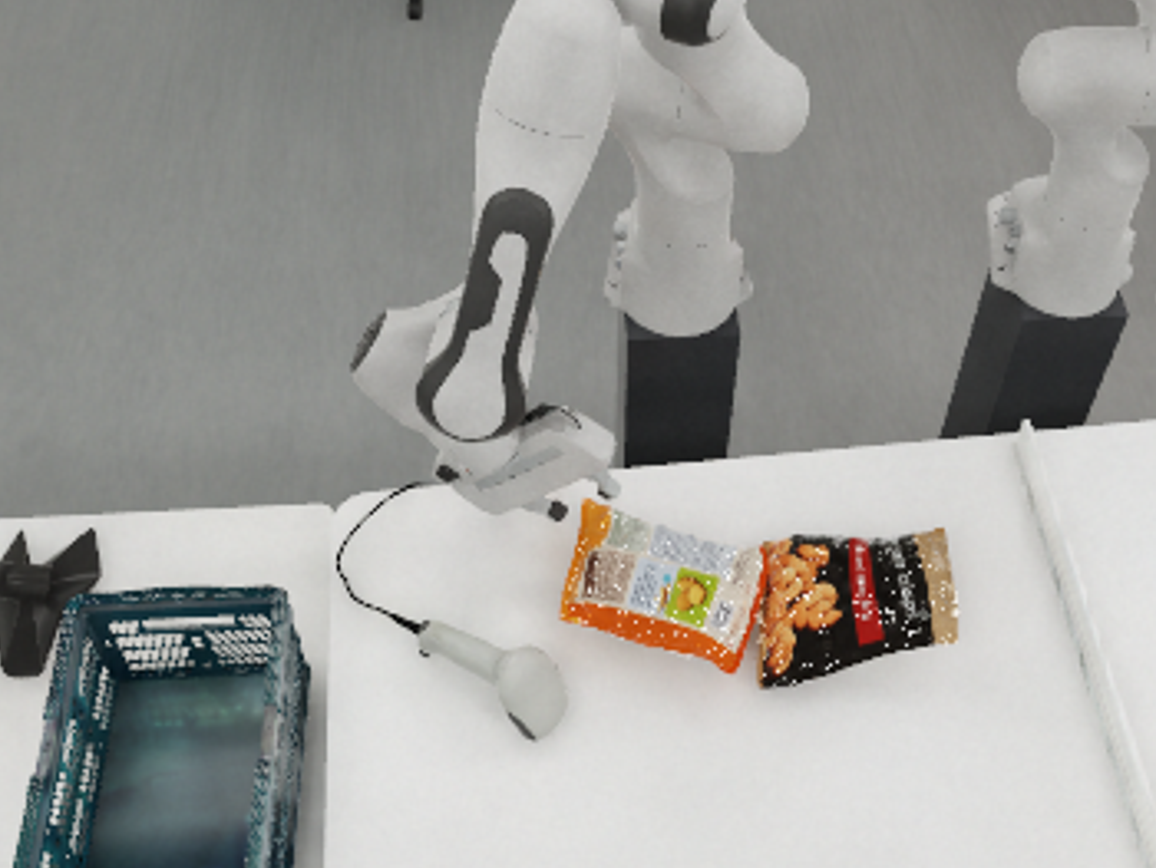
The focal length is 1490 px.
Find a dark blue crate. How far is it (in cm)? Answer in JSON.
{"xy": [196, 797], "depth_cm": 145.1}
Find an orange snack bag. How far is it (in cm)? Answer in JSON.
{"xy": [629, 562], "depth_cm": 153.3}
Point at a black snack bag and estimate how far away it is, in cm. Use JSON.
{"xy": [833, 618], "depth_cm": 152.3}
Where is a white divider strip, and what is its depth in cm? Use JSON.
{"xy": [1078, 602], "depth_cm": 157.9}
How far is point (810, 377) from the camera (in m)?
2.767
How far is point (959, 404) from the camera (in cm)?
218.5
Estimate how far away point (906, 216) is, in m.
3.060
